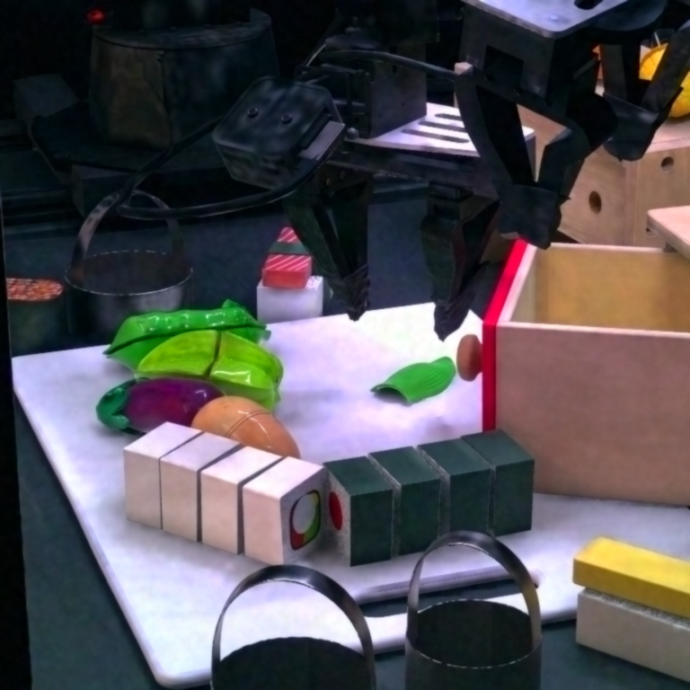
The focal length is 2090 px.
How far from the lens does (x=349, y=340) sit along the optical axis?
118.7 cm

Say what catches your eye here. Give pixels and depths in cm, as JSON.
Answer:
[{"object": "corn husk leaf", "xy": [407, 383], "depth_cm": 111.2}, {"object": "small metal container", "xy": [503, 661], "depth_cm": 86.7}, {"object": "white sushi slice", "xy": [181, 489], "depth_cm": 95.6}, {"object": "dark green block", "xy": [369, 522], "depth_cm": 93.2}]

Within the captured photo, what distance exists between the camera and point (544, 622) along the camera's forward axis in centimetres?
90.2

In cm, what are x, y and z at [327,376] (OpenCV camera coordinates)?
(-1.0, 1.7, 114.0)

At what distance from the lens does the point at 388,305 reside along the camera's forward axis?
4.134 ft

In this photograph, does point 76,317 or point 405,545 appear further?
point 76,317

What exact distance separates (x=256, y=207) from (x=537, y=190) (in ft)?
2.312

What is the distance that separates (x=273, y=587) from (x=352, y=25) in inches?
10.73

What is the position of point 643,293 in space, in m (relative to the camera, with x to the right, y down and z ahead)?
(0.153, -0.026, 1.068)

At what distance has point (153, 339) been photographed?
1.128 metres

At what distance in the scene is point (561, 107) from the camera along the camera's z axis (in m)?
0.702

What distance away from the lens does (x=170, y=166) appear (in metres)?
1.379

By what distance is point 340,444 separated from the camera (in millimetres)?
1059

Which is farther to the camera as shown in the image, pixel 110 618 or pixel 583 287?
pixel 583 287

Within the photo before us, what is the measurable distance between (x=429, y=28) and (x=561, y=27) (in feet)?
1.099

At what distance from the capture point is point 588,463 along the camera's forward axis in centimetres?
99.2

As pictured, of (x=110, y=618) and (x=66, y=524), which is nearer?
(x=110, y=618)

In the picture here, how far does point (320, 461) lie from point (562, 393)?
134mm
